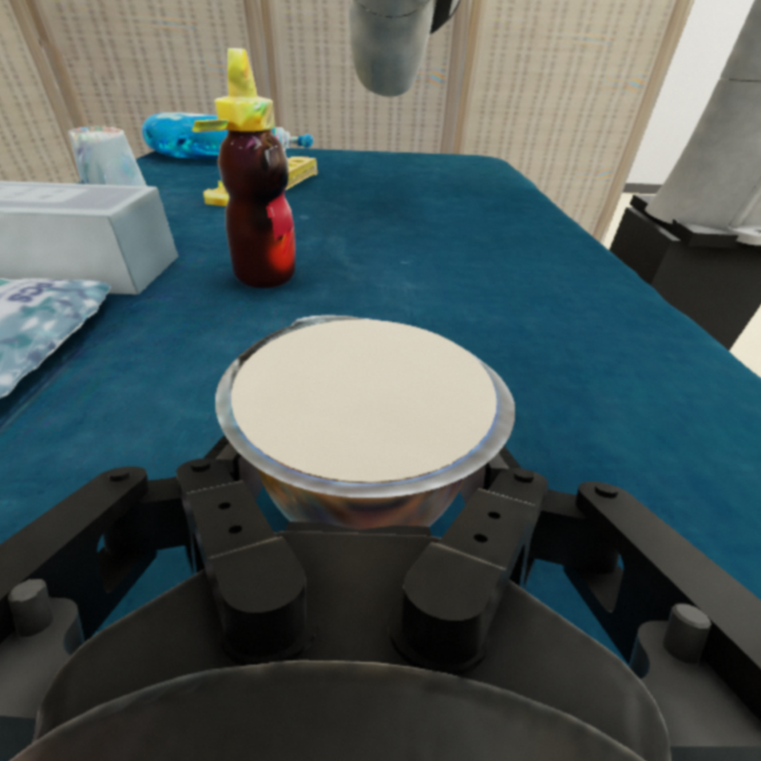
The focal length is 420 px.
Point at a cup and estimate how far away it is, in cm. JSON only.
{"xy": [399, 454], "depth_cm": 10.7}
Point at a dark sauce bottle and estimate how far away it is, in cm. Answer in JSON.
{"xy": [250, 194], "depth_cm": 30.2}
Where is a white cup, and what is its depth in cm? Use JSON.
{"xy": [102, 142], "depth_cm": 40.8}
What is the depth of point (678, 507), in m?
0.189
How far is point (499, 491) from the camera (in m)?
0.103
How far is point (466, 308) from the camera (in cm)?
33.5
